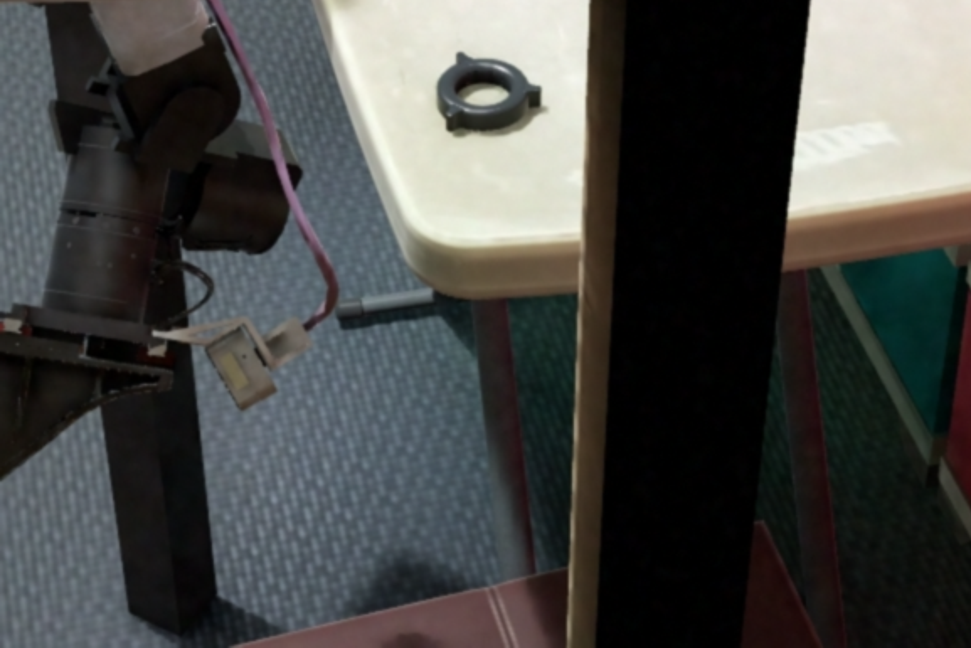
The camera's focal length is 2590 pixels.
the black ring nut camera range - 1.5 meters
